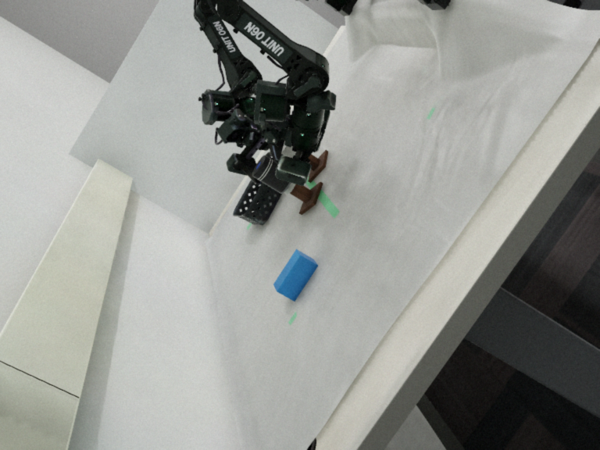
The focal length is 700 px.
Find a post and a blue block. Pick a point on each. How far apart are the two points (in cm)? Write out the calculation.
Post: pixel (305, 194), depth ≈ 149.5 cm
Blue block: pixel (294, 273), depth ≈ 127.1 cm
Difference across the image ≈ 15.6 cm
Depth difference = 149.5 - 127.1 = 22.4 cm
Distance = √(difference across the image² + depth difference²) = √(15.6² + 22.4²) = 27.3 cm
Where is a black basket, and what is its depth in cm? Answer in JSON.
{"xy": [266, 204], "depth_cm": 173.9}
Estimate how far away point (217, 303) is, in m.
1.708
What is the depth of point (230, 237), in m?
2.007
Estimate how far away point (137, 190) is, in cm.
224.4
